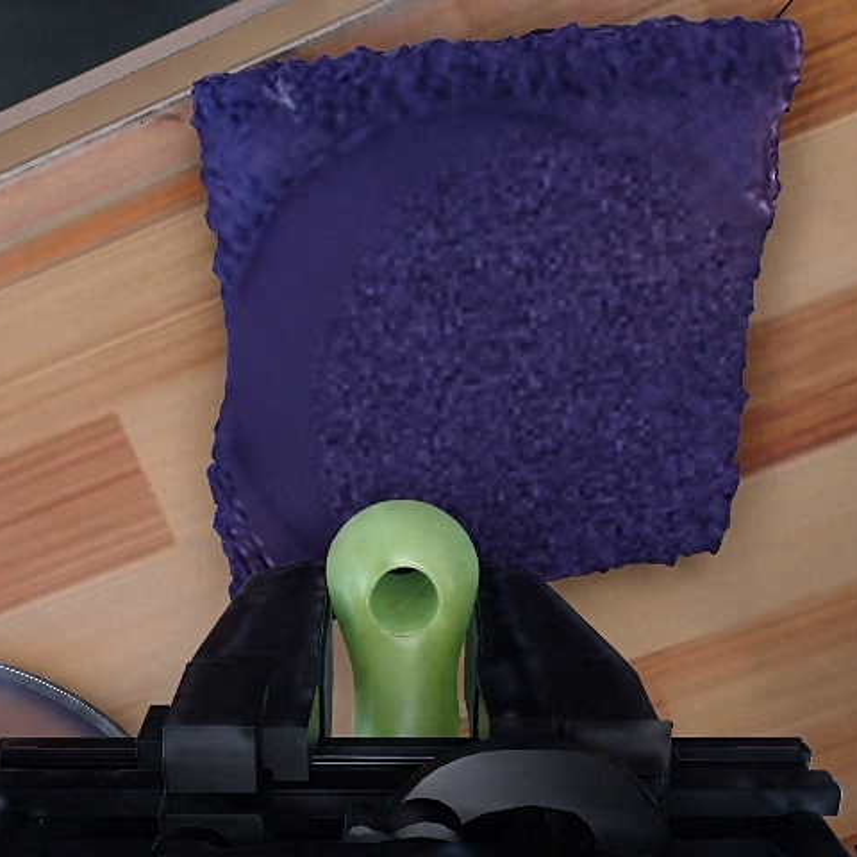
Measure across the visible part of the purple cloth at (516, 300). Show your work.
Physical span: about 9.4 cm
Opposite edges: (223, 318), (753, 286)
Span in the image = sqrt((753 - 223)^2 + (318 - 286)^2) = 531 px
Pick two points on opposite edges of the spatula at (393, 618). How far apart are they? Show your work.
Physical span: about 2.0 cm
Opposite edges: (336, 618), (469, 618)
Span in the image = 469 - 336 = 133 px
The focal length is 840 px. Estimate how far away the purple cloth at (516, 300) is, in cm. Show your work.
Depth = focal length * physical span / span in the image = 840 * 9.4 / 531 = 14.9 cm
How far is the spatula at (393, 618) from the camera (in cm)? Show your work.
Depth = focal length * physical span / span in the image = 840 * 2.0 / 133 = 12.6 cm
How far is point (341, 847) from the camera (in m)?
0.080
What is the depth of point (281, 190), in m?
0.142
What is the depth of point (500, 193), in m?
0.144
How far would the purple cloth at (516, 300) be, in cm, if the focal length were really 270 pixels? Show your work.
Depth = focal length * physical span / span in the image = 270 * 9.4 / 531 = 4.8 cm
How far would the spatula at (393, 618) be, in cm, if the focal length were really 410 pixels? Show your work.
Depth = focal length * physical span / span in the image = 410 * 2.0 / 133 = 6.2 cm
